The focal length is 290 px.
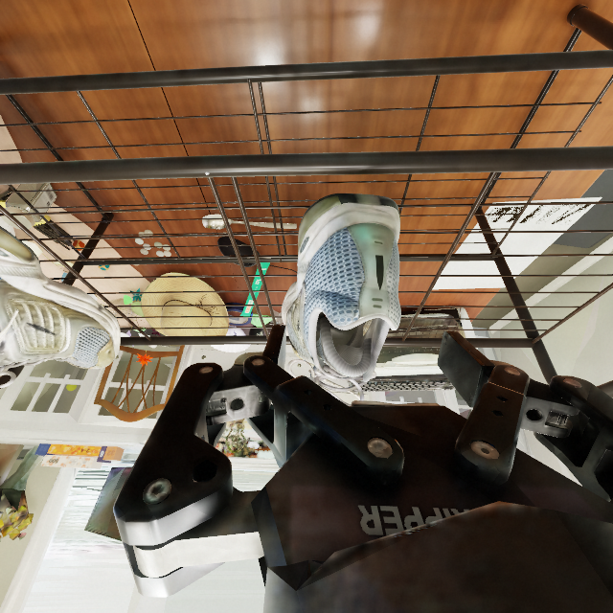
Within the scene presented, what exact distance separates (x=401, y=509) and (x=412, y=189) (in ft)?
1.988

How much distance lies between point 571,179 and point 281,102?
21.64 inches

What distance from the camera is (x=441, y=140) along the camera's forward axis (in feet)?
1.604

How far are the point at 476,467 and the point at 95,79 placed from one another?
45.3cm

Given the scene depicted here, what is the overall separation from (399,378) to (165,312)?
708 millimetres

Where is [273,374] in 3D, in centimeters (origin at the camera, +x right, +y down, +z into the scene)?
(-1.2, 2.4, 10.5)

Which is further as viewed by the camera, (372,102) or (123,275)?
(123,275)

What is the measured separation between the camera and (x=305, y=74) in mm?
296

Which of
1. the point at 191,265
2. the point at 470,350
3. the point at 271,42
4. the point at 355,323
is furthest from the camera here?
the point at 191,265

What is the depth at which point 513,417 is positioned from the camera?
8.2 cm

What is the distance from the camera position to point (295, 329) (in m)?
0.301

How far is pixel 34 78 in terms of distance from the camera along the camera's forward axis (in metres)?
0.310

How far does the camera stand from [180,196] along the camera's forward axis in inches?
23.64

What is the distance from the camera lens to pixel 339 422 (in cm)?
7.7

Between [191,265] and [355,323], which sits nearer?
[355,323]

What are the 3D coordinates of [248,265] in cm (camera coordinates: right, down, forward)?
(-14.8, -10.4, 73.6)

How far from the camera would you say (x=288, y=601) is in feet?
0.142
